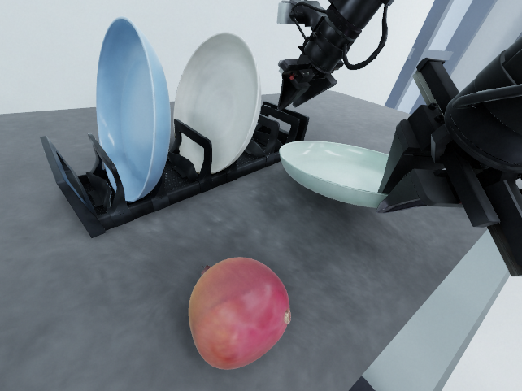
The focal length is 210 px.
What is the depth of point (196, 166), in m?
0.360
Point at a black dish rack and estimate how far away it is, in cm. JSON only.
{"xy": [171, 188], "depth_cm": 31.6}
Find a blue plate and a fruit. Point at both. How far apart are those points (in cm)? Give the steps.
Blue plate: pixel (127, 74), depth ≈ 27.1 cm
Fruit: pixel (227, 293), depth ≈ 12.9 cm
Offset across the image ≈ 27.7 cm
Depth offset = 27.1 − 12.9 = 14.2 cm
Straight-line distance = √(offset across the image² + depth offset²) = √(27.7² + 14.2²) = 31.1 cm
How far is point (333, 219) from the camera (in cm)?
30.4
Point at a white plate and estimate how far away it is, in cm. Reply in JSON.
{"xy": [224, 103], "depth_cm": 32.4}
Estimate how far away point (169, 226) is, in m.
0.267
